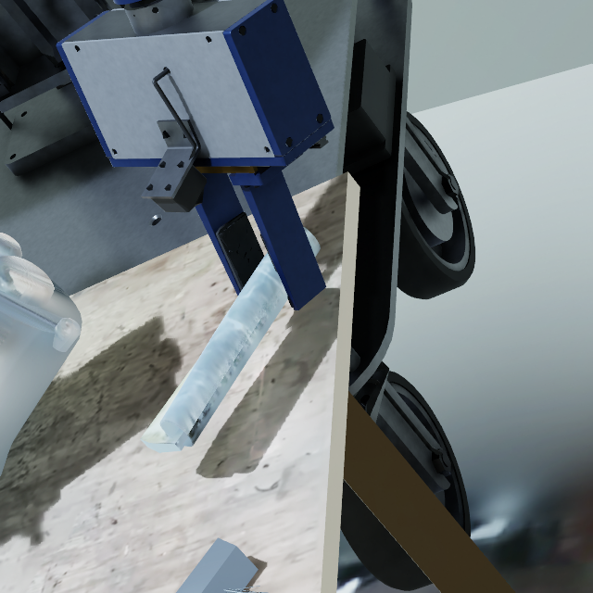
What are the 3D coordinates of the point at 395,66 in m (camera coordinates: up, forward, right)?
(0.193, 1.881, 0.083)

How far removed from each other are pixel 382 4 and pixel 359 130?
21.8cm

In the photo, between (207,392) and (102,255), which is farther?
(102,255)

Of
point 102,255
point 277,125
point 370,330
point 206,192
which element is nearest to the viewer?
point 277,125

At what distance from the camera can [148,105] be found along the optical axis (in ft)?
4.19

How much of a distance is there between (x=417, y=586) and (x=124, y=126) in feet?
2.01

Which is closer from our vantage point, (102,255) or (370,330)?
(370,330)

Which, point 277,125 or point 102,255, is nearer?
point 277,125

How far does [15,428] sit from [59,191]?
1.807ft

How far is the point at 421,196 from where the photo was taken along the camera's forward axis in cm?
203.5

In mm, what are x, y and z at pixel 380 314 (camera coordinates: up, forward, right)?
(-13, 1654, 62)

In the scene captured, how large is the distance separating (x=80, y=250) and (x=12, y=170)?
0.18m

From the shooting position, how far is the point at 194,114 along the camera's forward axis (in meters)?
1.25

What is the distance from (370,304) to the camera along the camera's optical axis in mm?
1670

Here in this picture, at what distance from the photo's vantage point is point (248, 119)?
1224 mm

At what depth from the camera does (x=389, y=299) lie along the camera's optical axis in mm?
1660

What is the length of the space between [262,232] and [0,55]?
70.5 cm

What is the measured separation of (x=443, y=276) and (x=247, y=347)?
746 millimetres

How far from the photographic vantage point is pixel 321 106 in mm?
1241

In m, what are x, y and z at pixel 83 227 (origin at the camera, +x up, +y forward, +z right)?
(0.056, 1.813, -0.172)

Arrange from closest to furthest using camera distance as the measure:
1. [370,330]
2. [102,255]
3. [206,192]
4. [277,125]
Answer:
[277,125] < [206,192] < [370,330] < [102,255]

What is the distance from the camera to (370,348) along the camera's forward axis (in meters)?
1.63

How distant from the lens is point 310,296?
131.4cm
